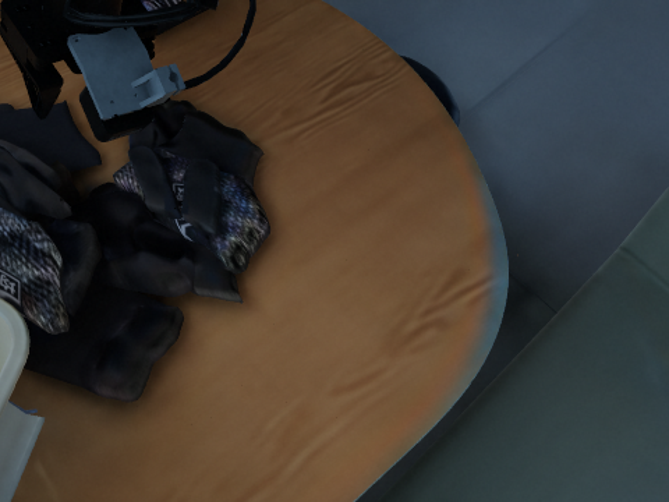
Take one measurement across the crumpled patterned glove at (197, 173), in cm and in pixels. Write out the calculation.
Real size: about 11.9 cm
Edges: (157, 146), (270, 224)
Apparent size = sqrt((270 - 157)^2 + (224 - 146)^2) = 137 px
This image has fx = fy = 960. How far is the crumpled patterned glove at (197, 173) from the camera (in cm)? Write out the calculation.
Distance = focal length * real size / apparent size = 960 * 11.9 / 137 = 83.4 cm
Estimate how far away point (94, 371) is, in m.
0.714
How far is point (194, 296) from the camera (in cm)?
78.4
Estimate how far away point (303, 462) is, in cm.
73.1
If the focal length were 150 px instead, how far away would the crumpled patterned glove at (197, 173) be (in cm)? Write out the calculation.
Distance = focal length * real size / apparent size = 150 * 11.9 / 137 = 13.0 cm
